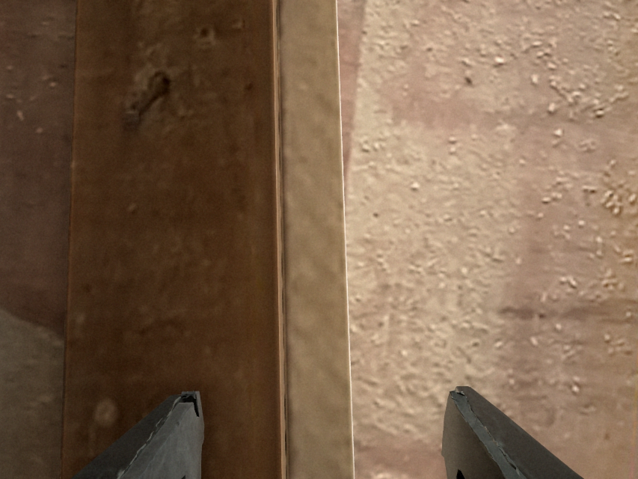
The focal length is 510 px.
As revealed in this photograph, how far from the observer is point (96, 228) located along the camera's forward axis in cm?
12.8

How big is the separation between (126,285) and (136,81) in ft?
0.176

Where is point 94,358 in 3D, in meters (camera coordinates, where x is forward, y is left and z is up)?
(0.124, 0.055, -0.029)

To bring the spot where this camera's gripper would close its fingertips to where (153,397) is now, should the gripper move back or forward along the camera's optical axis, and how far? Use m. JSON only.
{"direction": "forward", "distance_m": 0.029}

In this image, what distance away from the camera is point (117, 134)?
131 millimetres

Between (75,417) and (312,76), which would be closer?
(312,76)

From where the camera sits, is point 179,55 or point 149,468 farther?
point 179,55

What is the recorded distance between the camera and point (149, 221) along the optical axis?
128 mm

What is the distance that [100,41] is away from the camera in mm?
134

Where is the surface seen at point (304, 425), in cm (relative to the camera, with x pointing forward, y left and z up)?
(8.2, 0.2, -3.0)

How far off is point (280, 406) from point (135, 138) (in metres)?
0.077

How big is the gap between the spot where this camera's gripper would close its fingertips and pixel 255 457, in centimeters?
3.7

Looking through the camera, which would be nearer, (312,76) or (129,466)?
(129,466)

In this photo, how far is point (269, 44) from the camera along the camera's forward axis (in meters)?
0.134

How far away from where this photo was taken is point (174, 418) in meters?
0.081

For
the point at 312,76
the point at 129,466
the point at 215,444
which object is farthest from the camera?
the point at 215,444

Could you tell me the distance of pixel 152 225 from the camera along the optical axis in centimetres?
12.8

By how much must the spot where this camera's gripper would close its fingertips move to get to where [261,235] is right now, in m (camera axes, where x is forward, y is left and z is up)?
(0.034, 0.015, 0.034)

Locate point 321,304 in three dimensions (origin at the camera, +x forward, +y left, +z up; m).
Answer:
(0.085, 0.000, -0.011)

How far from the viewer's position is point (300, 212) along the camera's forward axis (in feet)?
0.285

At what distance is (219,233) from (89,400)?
0.051 m

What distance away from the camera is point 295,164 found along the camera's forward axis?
3.47 inches

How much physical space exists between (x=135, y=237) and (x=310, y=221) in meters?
0.061

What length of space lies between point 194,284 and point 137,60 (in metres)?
0.061

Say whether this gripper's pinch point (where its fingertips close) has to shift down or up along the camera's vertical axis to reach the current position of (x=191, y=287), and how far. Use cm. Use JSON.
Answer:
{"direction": "up", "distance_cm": 2.1}

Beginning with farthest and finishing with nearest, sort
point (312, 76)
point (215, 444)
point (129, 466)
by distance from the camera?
point (215, 444)
point (312, 76)
point (129, 466)

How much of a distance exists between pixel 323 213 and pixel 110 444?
8.1 cm
